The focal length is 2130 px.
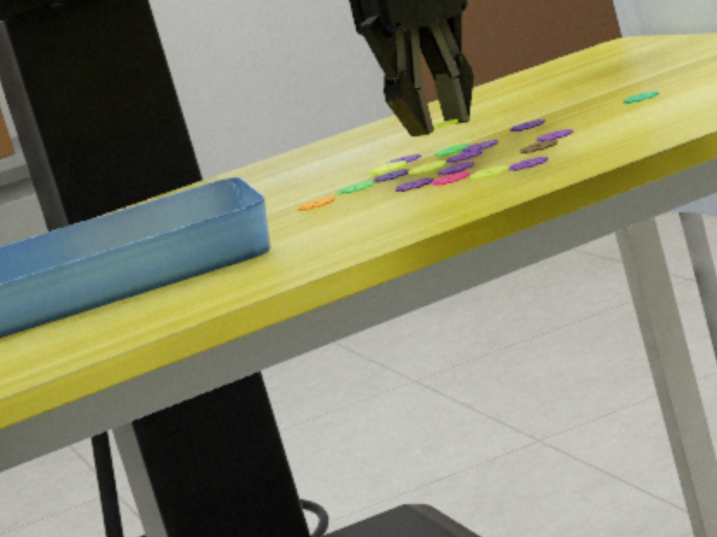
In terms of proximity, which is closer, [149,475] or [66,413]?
[66,413]

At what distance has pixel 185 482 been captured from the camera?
2254 mm

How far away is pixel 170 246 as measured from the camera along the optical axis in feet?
5.27

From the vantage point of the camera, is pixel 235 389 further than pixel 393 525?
No

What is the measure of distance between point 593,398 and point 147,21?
1.61m

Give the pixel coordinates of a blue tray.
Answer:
(222,230)

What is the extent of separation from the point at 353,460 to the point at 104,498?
1031 mm

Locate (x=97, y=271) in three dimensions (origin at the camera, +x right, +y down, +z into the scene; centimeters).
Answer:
(-19.5, 0.3, 159.8)

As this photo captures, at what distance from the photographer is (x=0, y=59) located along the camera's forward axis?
2.25 metres

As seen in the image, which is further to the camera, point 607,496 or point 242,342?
point 607,496

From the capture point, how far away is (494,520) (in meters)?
3.14

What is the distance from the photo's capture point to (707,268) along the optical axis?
237.0 centimetres

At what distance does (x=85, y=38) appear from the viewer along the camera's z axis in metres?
2.17

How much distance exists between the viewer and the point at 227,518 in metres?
2.27

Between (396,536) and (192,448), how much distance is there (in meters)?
0.36

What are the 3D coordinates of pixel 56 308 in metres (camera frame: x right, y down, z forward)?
(-0.226, 0.030, 1.599)

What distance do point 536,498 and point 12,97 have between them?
4.059ft

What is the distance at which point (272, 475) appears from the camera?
7.492 feet
